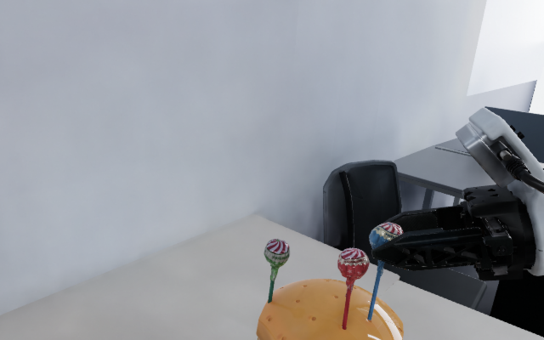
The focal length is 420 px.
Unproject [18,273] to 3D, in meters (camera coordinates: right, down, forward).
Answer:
(-0.423, 0.172, 0.707)

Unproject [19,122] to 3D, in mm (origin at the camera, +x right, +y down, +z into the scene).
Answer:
(-388, -72, 651)

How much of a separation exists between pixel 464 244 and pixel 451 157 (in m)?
1.934

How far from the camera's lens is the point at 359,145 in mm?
1628

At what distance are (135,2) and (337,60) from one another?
74.3 centimetres

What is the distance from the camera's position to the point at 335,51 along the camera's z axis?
1.314 metres

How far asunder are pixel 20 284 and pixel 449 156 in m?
1.903

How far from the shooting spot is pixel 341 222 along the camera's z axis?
144.1 centimetres

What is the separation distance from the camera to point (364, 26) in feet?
4.678

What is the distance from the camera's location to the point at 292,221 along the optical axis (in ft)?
4.468

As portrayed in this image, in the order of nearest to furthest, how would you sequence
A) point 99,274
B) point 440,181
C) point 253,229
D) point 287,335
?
point 287,335
point 99,274
point 253,229
point 440,181

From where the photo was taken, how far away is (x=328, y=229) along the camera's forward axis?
1.414m

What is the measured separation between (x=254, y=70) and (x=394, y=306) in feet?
2.031

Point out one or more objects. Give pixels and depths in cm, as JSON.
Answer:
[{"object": "green lollipop", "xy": [274, 247], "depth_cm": 41.6}, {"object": "red lollipop", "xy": [353, 261], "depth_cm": 37.1}]

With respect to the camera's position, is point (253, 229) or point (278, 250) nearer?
point (278, 250)

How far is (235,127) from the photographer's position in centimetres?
103.7

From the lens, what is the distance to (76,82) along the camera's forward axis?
0.705 meters
